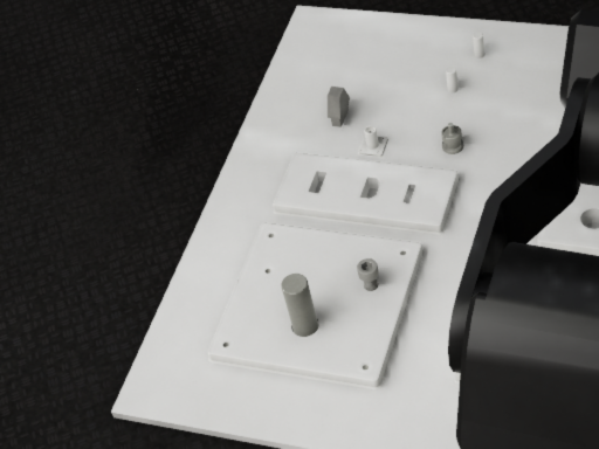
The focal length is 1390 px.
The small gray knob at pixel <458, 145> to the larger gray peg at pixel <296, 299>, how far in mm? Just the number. 187
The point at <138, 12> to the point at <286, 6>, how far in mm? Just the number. 122
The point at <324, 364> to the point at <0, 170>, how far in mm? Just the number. 322
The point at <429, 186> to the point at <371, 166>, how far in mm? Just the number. 45
